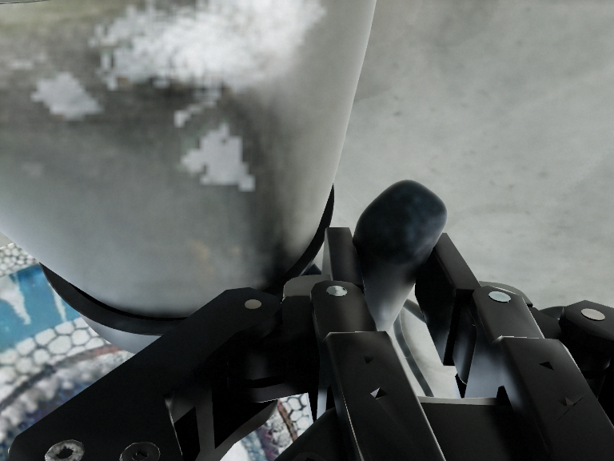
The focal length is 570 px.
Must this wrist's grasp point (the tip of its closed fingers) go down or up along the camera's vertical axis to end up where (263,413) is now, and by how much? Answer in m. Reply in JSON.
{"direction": "down", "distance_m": 0.030}

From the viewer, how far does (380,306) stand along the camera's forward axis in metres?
0.167

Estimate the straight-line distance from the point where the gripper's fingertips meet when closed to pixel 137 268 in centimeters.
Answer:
7.4

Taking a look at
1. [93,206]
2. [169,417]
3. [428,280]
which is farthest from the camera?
[428,280]

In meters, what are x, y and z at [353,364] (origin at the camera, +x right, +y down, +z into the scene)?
(0.008, 0.022, 0.092)

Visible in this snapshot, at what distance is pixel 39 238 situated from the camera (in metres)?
0.159

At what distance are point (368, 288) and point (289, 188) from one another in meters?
0.038

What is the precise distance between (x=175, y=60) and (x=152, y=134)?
17 millimetres

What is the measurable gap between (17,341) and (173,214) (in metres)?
0.285

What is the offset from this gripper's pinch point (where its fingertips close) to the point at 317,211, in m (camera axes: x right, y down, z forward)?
(-0.018, -0.016, 0.042)

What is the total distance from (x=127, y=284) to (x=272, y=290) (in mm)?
63

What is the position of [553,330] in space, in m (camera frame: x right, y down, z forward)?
(0.053, 0.022, 0.123)

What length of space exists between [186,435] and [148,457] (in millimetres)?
28

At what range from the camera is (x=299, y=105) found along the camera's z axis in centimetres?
13.8

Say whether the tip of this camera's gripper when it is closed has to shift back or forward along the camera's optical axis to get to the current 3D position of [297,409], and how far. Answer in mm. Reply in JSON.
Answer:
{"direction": "forward", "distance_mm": 280}

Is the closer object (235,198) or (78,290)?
(235,198)

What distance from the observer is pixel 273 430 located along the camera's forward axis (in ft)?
1.454

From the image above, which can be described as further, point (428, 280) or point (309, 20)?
point (428, 280)

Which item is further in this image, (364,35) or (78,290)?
(78,290)

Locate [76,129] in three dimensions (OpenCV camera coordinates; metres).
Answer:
(-0.046, -0.020, 0.114)

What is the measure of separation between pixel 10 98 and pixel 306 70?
0.062m

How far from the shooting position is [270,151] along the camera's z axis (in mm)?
144

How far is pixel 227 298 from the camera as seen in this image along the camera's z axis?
0.118 meters

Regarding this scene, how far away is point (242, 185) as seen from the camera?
5.87 inches

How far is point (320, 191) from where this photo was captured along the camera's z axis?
0.197 m

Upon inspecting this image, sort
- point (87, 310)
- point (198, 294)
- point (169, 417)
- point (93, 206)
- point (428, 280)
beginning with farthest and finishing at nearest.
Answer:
point (87, 310), point (198, 294), point (428, 280), point (93, 206), point (169, 417)

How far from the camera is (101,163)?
123 millimetres
